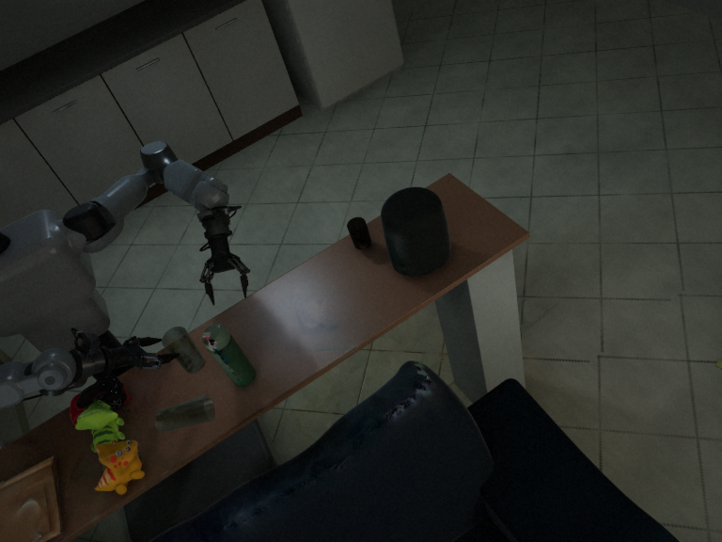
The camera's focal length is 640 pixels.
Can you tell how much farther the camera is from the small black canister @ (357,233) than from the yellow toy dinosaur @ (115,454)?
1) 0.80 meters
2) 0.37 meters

2)

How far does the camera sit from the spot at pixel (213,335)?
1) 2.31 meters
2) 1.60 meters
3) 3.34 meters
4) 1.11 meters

2)

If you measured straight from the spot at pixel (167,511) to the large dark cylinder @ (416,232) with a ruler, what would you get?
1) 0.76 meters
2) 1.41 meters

2)

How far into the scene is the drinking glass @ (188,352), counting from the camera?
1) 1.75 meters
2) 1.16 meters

1)

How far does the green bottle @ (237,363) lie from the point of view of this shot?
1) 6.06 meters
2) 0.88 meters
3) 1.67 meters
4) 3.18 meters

3)

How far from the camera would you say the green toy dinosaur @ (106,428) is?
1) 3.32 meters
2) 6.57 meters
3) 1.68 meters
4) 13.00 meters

3)

